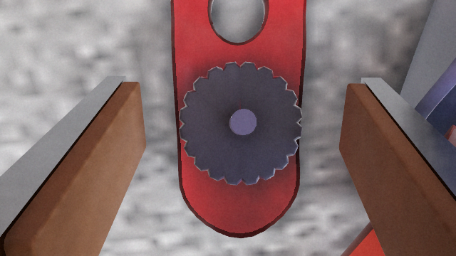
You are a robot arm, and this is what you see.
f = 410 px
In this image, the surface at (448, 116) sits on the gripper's right.
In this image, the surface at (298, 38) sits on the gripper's right.
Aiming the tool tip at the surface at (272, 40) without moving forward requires 0.7 centimetres right and 1.2 centimetres up.
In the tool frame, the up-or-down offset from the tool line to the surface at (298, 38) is 1.4 centimetres up.
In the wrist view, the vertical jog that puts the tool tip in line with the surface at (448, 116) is 0.5 centimetres down.
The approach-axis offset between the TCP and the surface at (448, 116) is 1.2 centimetres.
